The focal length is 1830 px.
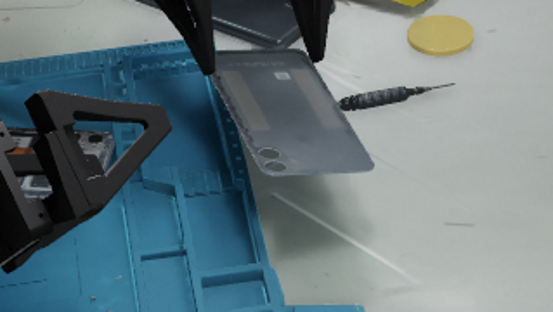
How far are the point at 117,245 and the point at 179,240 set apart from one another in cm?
4.1

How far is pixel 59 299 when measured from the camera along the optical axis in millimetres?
1150

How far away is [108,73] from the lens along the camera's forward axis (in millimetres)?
1342

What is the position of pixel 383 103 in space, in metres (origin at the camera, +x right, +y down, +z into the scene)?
(0.076, -0.038, 1.298)

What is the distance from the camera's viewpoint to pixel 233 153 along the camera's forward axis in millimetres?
1247

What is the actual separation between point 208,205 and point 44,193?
0.364 feet

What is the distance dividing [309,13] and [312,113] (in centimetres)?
10.4

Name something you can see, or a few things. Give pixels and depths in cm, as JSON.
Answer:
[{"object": "grey phone back cover", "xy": [293, 110], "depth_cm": 119.0}, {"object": "flat yellow disc", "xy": [449, 40], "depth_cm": 135.6}]

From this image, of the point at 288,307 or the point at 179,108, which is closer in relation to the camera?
the point at 288,307

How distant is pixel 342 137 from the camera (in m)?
1.165

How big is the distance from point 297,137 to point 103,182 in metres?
0.265

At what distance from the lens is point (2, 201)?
3.010ft

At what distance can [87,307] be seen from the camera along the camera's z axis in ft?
3.744

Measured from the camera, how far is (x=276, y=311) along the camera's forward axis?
1115 millimetres

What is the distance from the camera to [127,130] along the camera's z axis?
4.222 feet

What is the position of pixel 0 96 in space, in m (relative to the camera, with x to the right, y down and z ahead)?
(-0.201, -0.044, 1.334)
